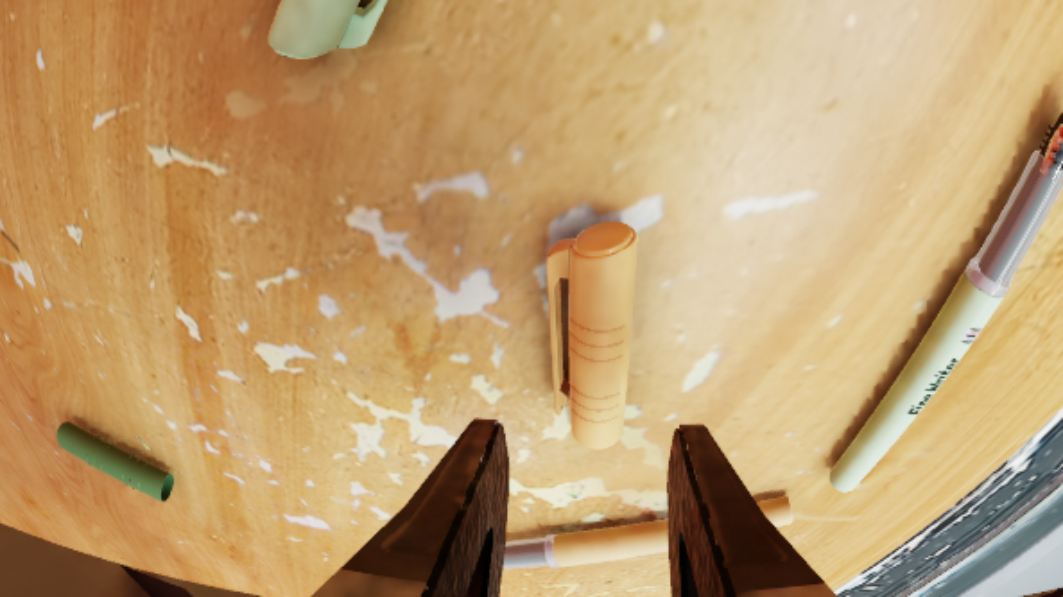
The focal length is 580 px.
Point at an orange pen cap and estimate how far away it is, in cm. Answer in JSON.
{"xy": [594, 287], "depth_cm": 10.6}
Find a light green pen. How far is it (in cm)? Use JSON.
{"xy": [1035, 199], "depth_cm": 9.7}
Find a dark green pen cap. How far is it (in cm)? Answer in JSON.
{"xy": [147, 472], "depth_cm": 16.7}
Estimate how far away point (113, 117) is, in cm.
9.5
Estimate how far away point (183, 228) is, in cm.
11.2
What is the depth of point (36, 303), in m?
0.128
